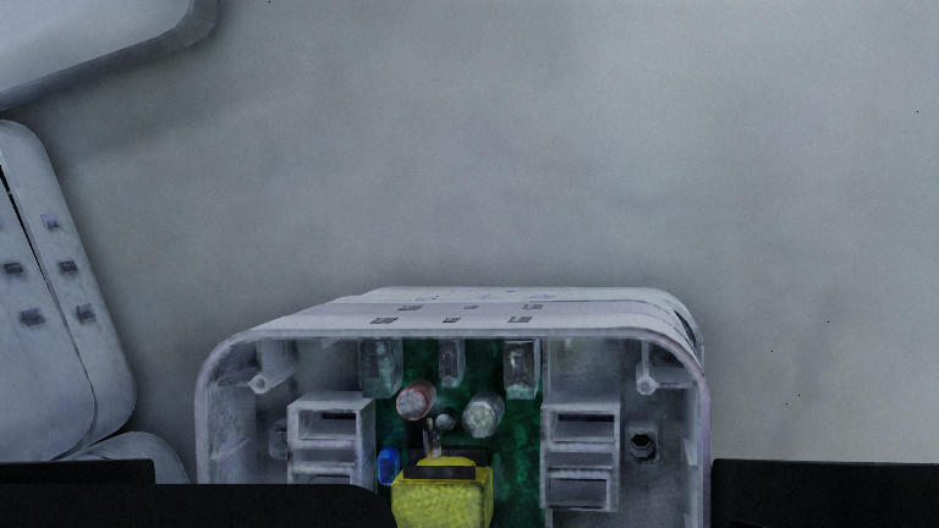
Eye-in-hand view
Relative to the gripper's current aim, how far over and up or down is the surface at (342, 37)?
left by 2.7 cm, up by 7.9 cm
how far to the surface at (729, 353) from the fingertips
11.7 cm
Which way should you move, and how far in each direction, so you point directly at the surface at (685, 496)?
right by 4.8 cm, down by 0.7 cm
